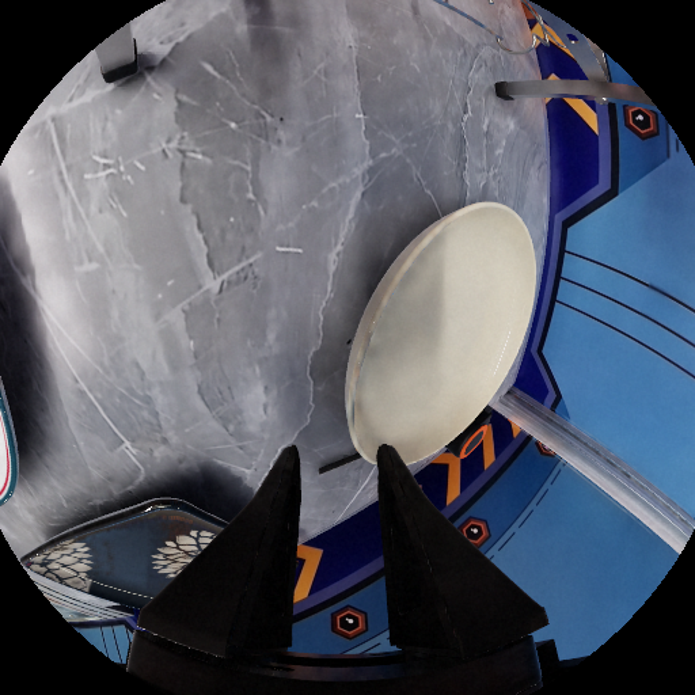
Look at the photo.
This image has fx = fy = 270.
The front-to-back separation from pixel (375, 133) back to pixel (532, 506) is 175mm.
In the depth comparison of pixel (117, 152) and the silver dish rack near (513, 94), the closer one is pixel (117, 152).
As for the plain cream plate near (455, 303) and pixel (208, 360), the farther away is the plain cream plate near (455, 303).
